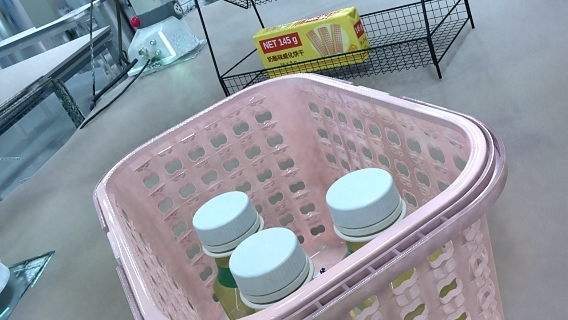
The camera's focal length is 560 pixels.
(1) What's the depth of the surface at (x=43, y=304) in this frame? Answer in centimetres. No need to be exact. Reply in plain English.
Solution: The distance from the camera to the surface at (x=43, y=304) comes out to 66 centimeters.
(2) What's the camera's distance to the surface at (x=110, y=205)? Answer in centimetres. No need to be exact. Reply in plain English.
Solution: Along the camera's viewing axis, the surface at (x=110, y=205) is 38 centimeters out.
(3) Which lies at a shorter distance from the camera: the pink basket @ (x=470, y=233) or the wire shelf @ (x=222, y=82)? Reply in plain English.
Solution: In the comparison between the pink basket @ (x=470, y=233) and the wire shelf @ (x=222, y=82), the closer to the camera is the pink basket.
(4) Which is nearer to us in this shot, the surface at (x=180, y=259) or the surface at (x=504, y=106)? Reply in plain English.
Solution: Between the surface at (x=180, y=259) and the surface at (x=504, y=106), the one more in the foreground is the surface at (x=180, y=259).
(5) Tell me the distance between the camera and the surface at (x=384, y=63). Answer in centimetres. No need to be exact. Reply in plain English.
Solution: Relative to the camera, the surface at (x=384, y=63) sits at a depth of 91 centimeters.
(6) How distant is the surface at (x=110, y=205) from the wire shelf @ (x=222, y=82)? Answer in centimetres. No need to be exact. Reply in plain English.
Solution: In the real scene, the wire shelf @ (x=222, y=82) and the surface at (x=110, y=205) are separated by 63 centimeters, point to point.
